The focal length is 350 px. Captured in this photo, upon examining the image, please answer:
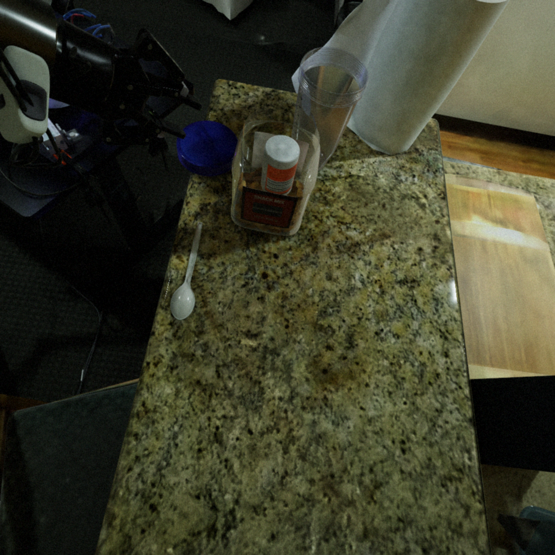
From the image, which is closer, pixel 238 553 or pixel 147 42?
pixel 147 42

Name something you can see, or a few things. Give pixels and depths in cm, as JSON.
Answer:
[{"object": "container", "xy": [262, 205], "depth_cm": 53.2}, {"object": "white spoon", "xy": [186, 307], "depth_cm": 52.9}]

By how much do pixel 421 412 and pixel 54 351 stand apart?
4.602 feet

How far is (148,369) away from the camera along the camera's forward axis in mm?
496

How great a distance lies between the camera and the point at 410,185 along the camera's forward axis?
69.7 centimetres

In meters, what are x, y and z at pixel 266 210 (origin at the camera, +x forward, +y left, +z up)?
(0.542, 0.017, 0.104)

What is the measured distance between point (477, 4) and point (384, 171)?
0.929ft

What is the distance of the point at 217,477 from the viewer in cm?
45.5

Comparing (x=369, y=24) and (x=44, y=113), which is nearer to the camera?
(x=44, y=113)

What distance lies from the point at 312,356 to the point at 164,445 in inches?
9.31

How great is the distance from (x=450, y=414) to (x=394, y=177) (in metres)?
0.440

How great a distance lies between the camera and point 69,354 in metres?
1.394

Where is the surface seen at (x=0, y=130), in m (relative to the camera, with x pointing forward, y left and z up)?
(0.348, 0.274, 0.146)

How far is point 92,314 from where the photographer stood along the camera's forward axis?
1467 mm

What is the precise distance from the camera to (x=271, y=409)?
49.7 cm

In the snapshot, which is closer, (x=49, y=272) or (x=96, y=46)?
(x=96, y=46)

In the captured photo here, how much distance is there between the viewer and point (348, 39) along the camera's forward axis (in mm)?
645

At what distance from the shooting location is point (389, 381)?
535 mm
